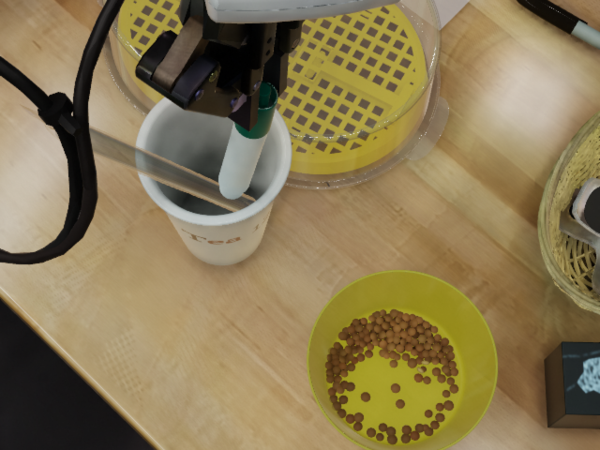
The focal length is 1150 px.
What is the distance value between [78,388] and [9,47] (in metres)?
0.963

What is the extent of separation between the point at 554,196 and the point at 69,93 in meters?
0.349

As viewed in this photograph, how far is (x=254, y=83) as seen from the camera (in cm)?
51.8

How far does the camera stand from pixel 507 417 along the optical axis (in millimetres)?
758

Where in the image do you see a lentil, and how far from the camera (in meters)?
(359, 339), 0.767 meters

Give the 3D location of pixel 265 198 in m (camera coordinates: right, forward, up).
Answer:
(-0.020, 0.662, 0.015)

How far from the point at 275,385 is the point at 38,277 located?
177 millimetres

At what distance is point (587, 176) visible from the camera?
2.603 ft

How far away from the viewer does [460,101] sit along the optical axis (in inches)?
32.84

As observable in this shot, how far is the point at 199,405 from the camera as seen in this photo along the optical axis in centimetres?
75.6

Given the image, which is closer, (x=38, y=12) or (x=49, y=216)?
(x=49, y=216)

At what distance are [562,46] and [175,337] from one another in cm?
35.5

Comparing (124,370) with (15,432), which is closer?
(124,370)

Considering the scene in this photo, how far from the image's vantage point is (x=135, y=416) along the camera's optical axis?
2.469 feet

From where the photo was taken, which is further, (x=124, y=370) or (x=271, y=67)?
(x=124, y=370)

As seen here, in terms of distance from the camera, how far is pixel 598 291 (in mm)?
765

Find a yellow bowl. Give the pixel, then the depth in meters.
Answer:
(441, 307), 0.761 meters

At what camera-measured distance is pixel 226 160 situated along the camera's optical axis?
24.40 inches

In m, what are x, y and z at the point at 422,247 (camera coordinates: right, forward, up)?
(0.085, 0.796, -0.015)

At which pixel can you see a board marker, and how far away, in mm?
(237,167), 615 mm
